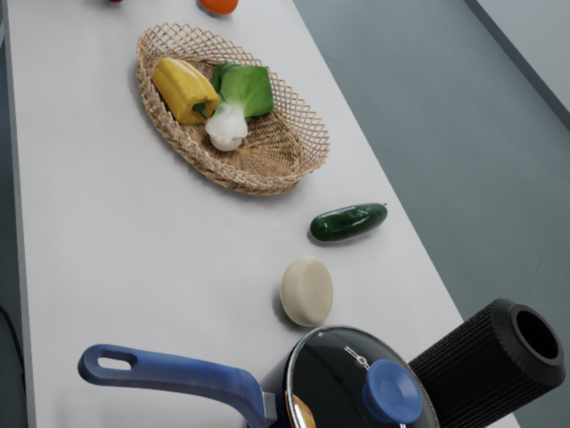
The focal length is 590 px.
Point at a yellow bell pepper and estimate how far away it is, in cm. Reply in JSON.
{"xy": [195, 93], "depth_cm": 75.7}
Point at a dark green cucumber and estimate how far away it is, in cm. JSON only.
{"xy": [340, 225], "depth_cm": 78.1}
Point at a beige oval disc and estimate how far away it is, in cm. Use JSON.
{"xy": [313, 284], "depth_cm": 65.6}
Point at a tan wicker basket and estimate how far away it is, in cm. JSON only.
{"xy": [264, 160], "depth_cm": 82.6}
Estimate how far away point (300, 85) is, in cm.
105.9
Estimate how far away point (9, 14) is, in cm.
75.8
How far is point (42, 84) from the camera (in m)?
0.708
